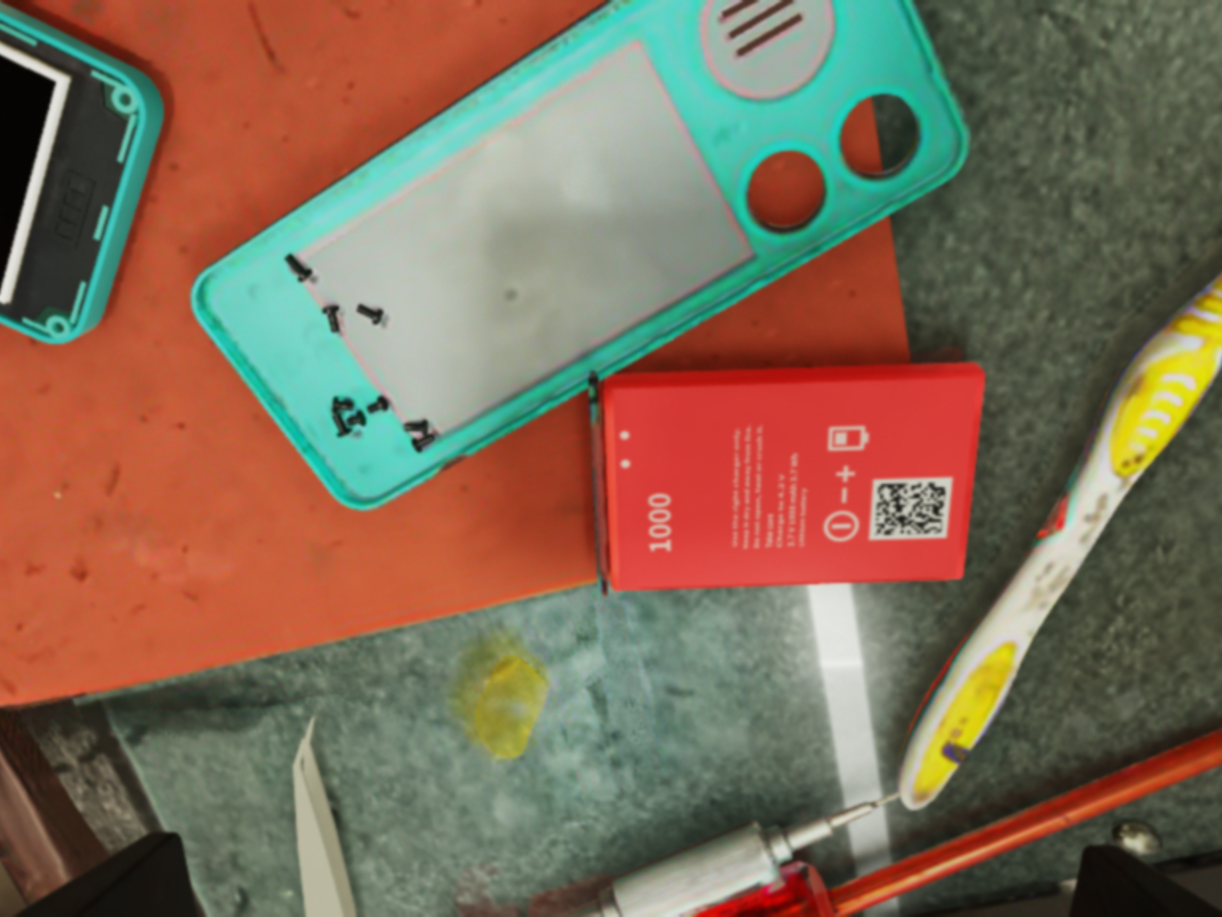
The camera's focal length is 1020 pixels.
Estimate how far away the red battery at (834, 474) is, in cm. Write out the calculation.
Actual size ≈ 6.6 cm
Endpoints: (608, 482), (974, 470)
Size in pixels = √((974 - 608)² + (482 - 470)²) = 366 px
Depth = focal length · actual size / size in pixels = 1020 · 6.6 / 366 = 18.4 cm
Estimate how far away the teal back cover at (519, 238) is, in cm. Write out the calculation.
Actual size ≈ 12.8 cm
Endpoints: (253, 392), (918, 9)
Size in pixels = √((918 - 253)² + (392 - 9)²) = 767 px
Depth = focal length · actual size / size in pixels = 1020 · 12.8 / 767 = 17.0 cm
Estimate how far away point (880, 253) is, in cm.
17.4
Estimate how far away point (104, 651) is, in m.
0.210
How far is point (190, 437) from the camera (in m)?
0.191
